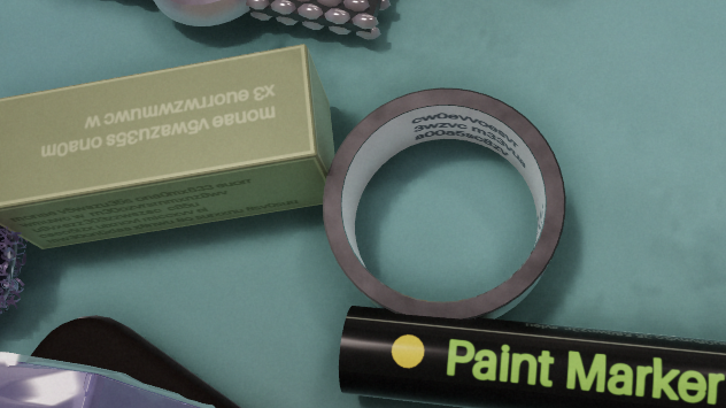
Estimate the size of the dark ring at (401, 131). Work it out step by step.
Physical size: about 3.9 cm
Edge pixels: (324, 192), (564, 212)
Size in pixels = sqrt((564 - 324)^2 + (212 - 192)^2) = 241 px
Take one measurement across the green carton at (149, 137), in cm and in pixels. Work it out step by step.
Physical size: about 2.8 cm
Edge pixels: (139, 73), (165, 229)
Size in pixels = sqrt((165 - 139)^2 + (229 - 73)^2) = 158 px
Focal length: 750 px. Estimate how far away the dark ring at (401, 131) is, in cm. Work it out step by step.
Distance = focal length * physical size / size in pixels = 750 * 3.9 / 241 = 12.1 cm
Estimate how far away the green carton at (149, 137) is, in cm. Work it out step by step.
Distance = focal length * physical size / size in pixels = 750 * 2.8 / 158 = 13.3 cm
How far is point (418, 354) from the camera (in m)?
0.112
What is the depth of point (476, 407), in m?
0.115
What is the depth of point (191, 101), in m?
0.125
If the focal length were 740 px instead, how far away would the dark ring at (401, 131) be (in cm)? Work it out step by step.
Distance = focal length * physical size / size in pixels = 740 * 3.9 / 241 = 12.0 cm
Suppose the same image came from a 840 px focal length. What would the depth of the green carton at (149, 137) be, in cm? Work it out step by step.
Distance = focal length * physical size / size in pixels = 840 * 2.8 / 158 = 14.9 cm
